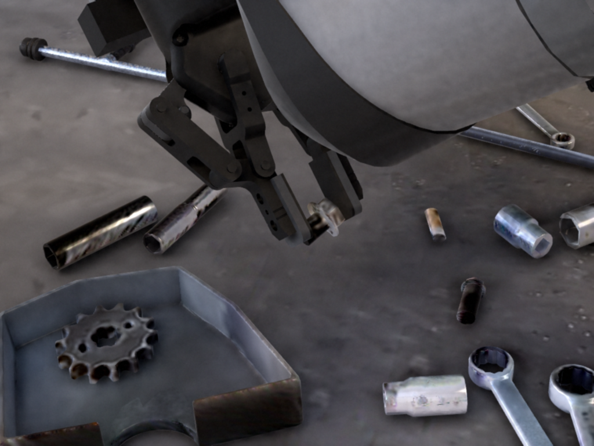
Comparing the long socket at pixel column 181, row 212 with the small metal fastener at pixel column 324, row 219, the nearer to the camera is the small metal fastener.
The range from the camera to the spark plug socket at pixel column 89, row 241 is 0.772 m.
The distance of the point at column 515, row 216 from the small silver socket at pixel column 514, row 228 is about 0.008 m.
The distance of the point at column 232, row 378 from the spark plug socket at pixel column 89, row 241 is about 0.159 m.
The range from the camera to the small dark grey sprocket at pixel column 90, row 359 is 0.674 m.
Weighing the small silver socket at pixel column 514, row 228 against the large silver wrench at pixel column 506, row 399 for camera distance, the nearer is the large silver wrench.
